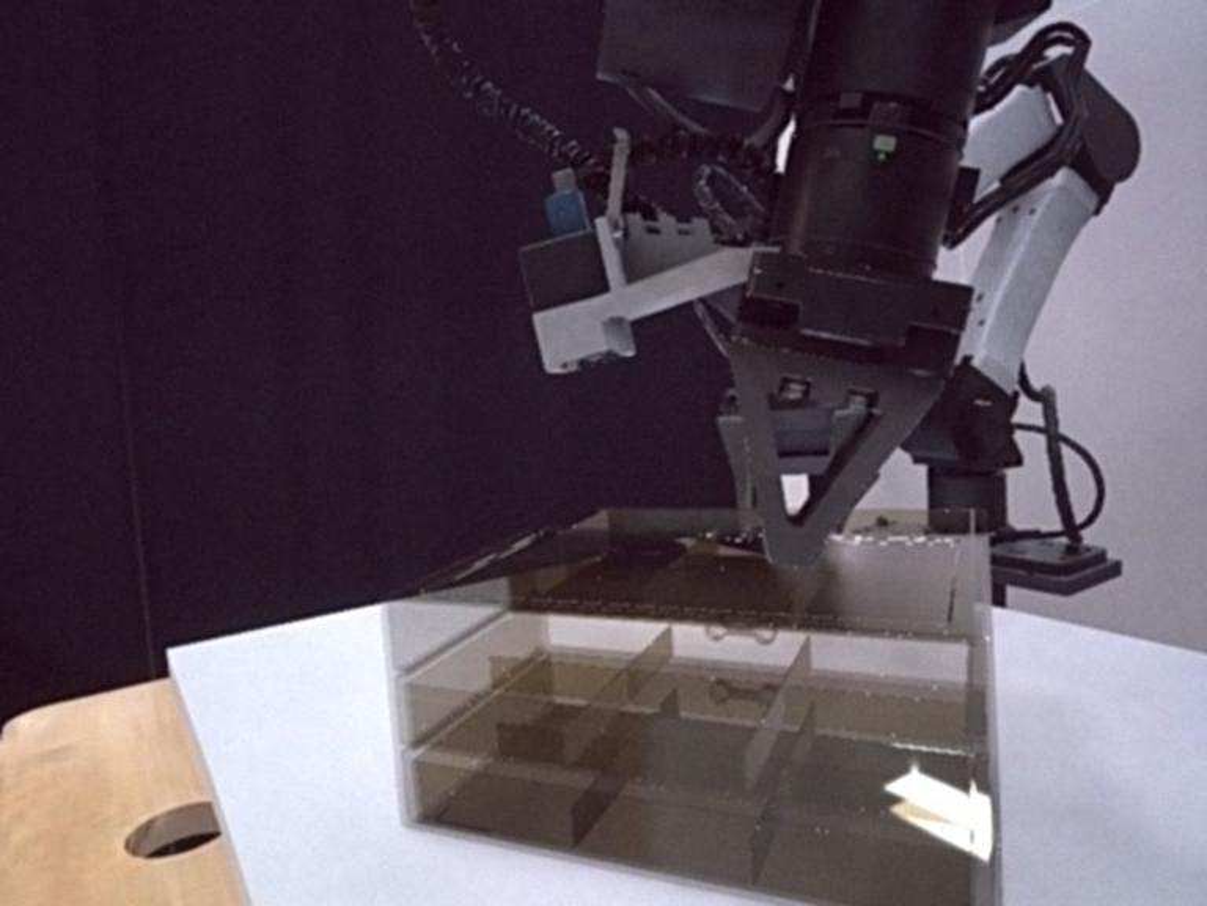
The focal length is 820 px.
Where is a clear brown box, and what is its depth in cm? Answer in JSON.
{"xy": [687, 686], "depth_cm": 28.7}
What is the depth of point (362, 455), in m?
1.575
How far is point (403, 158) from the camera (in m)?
1.530
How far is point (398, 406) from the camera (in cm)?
162.8
